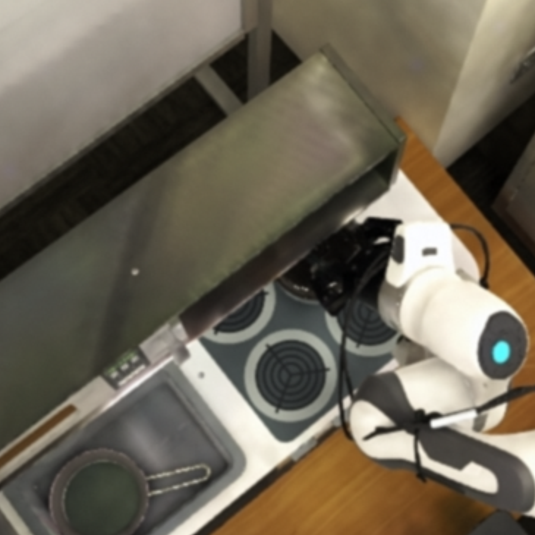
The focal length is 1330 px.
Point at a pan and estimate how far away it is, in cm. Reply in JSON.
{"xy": [85, 496], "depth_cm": 171.4}
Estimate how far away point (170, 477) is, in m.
1.733
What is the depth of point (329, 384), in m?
1.721
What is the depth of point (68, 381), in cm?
133.0
